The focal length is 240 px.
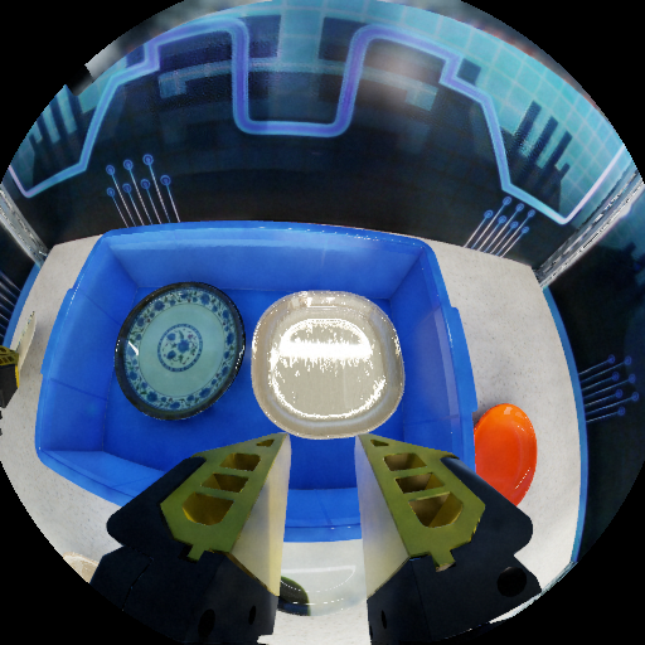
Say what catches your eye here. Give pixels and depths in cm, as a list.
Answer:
- clear plate [318, 364]: 22.9 cm
- teal patterned plate [180, 374]: 20.9 cm

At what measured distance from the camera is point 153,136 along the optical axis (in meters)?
0.183

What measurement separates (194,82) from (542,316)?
0.662 metres

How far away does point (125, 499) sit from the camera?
0.088 metres

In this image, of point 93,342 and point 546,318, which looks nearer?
point 93,342

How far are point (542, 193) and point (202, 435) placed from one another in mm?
587

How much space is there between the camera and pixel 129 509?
0.026 metres

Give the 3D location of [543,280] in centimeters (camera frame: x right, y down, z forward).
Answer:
(52.6, -10.1, 39.9)

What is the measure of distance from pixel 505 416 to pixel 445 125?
1.230ft

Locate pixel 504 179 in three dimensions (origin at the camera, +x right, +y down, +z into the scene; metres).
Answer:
(0.273, -0.214, 0.244)

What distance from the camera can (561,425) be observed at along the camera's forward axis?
0.246 meters

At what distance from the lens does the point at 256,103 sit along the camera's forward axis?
0.588 feet

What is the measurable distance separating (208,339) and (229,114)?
25.5 centimetres

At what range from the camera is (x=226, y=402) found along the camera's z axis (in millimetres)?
214

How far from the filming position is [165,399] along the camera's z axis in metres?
0.193

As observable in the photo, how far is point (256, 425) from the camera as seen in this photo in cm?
20.9

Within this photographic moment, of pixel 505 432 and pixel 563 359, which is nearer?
pixel 505 432

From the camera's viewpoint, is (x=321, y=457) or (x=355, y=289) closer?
(x=321, y=457)
